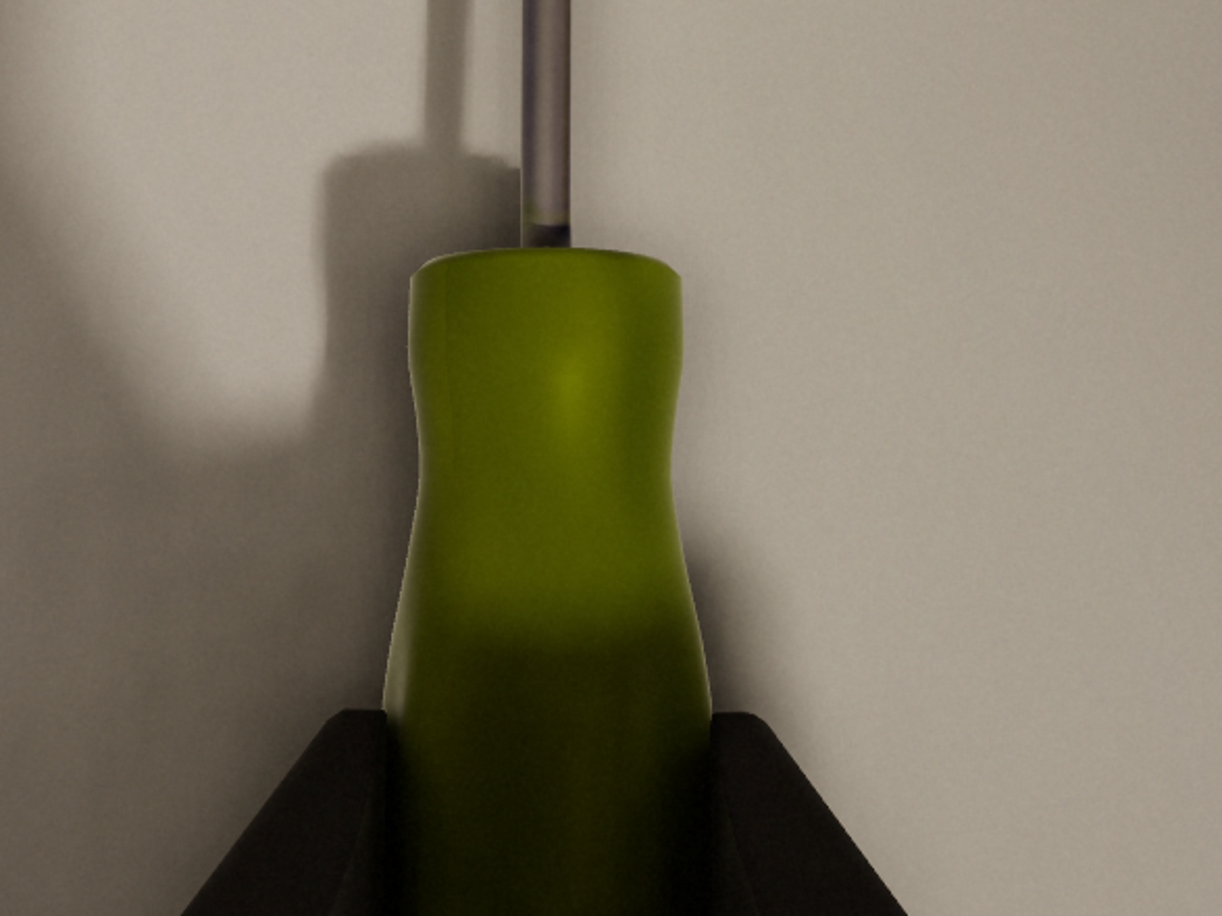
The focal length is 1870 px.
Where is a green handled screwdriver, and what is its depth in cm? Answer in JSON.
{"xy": [565, 452], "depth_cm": 10.3}
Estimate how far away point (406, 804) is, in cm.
10.2
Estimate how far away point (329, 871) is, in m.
0.087
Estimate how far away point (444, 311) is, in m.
0.106
